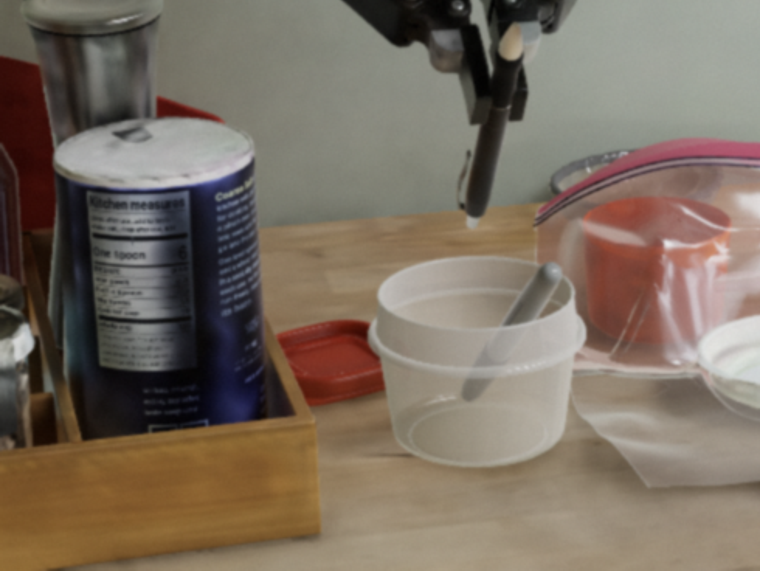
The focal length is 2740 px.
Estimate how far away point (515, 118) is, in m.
1.110
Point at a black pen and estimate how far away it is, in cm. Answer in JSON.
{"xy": [489, 151], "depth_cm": 112.5}
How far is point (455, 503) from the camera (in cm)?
116.4
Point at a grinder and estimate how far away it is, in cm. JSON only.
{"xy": [95, 22], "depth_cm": 117.8}
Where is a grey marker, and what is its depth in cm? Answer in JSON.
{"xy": [532, 303], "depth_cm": 115.9}
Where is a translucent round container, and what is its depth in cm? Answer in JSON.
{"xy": [444, 309], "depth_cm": 125.2}
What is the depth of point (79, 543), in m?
1.111
